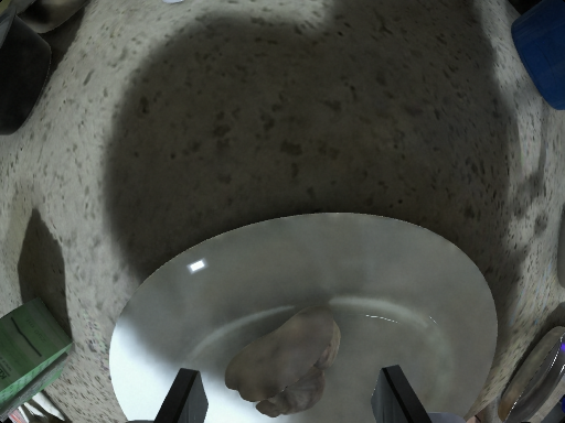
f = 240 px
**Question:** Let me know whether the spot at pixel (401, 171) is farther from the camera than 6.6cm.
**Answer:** yep

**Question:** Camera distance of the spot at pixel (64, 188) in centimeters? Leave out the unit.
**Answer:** 9.8

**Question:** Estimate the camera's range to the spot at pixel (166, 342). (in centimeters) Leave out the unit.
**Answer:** 8.5

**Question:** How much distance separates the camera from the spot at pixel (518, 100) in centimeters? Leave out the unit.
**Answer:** 10.0

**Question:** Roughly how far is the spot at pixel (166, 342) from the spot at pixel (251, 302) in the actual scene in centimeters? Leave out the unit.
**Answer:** 4.4

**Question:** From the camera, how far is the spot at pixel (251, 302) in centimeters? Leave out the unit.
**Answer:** 8.6

